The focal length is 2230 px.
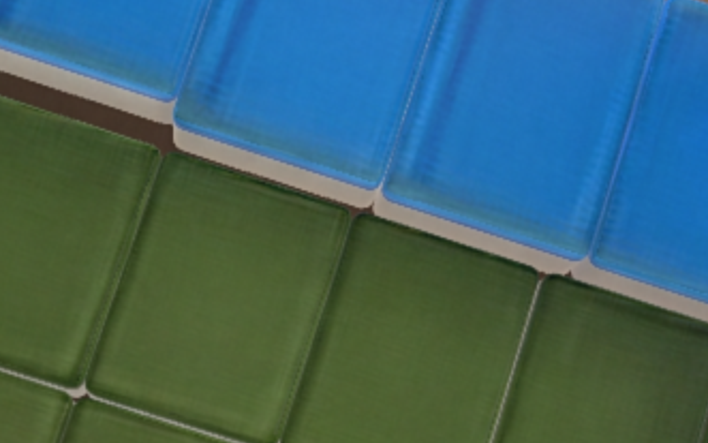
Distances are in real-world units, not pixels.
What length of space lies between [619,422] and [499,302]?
0.080 feet

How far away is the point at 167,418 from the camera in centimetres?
31.7

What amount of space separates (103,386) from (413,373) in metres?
0.043

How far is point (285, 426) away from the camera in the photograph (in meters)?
0.317

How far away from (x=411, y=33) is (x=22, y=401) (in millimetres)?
75

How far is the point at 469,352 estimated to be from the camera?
31.9cm

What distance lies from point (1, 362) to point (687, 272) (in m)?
0.098

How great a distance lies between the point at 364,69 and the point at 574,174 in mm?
34

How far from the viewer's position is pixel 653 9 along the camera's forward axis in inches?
12.85

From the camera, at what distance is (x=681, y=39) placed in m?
0.326

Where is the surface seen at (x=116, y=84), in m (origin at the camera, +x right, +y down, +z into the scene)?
(-0.034, -0.020, 0.322)

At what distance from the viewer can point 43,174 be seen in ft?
1.047

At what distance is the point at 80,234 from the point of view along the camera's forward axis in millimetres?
318

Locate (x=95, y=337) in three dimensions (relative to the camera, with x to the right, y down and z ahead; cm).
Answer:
(-3.6, 1.6, 31.7)

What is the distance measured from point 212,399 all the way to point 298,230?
2.7 centimetres

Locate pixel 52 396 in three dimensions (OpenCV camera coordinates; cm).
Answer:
(-4.2, 2.4, 31.4)

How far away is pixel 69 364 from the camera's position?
315mm

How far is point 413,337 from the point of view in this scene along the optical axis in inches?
12.56
